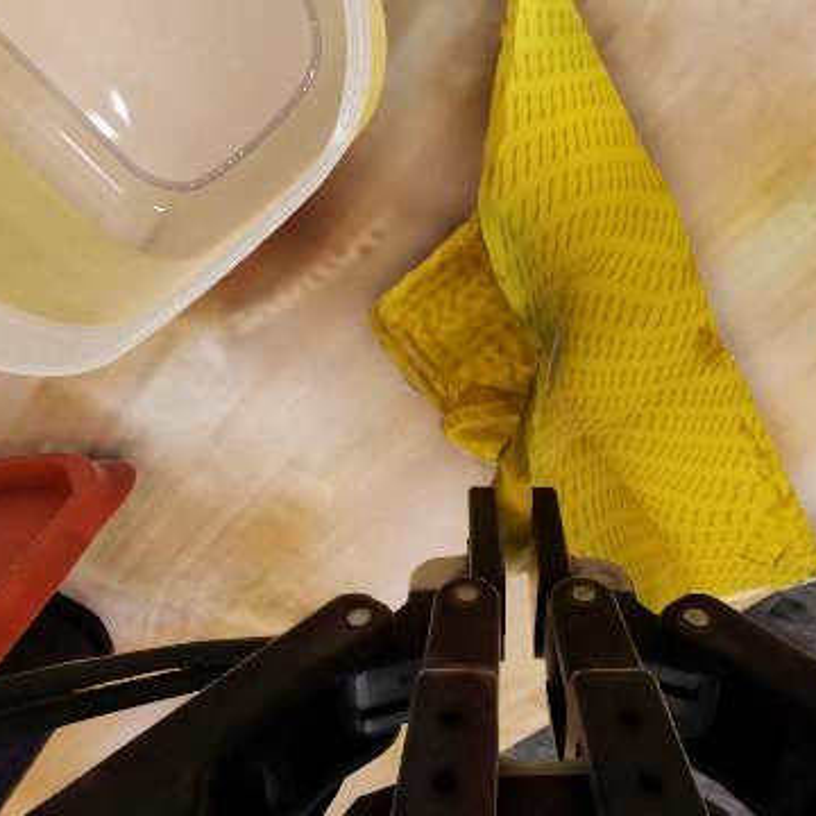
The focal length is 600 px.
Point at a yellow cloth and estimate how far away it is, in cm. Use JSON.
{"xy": [595, 241], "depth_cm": 14.4}
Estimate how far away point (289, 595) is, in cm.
25.1
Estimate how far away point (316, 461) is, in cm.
21.6
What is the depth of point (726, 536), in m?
0.206
